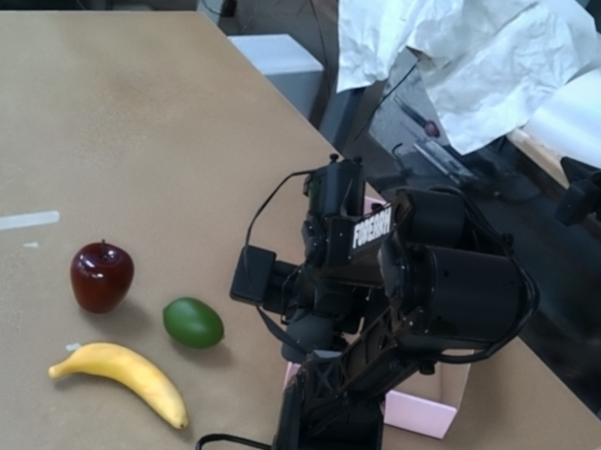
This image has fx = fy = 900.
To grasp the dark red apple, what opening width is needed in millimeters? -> 75
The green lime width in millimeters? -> 75
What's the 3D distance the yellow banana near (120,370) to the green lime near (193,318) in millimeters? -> 106
